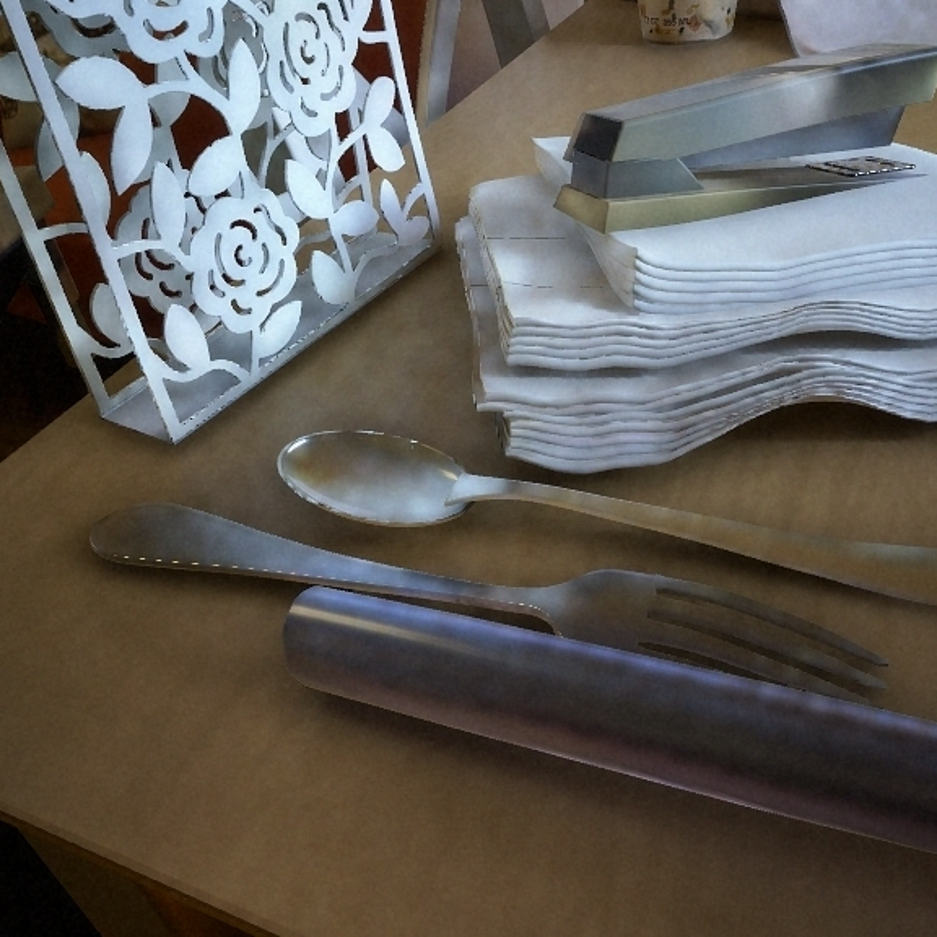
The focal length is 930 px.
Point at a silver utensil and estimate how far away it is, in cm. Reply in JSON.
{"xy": [592, 599], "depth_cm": 20.9}
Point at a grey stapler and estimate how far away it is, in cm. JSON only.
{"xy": [745, 114], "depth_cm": 29.4}
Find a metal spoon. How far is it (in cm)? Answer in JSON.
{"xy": [340, 474], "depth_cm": 27.3}
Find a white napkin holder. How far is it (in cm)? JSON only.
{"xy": [293, 321], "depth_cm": 33.4}
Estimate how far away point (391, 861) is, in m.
0.181
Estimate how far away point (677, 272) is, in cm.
26.6
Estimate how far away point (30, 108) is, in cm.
154.8
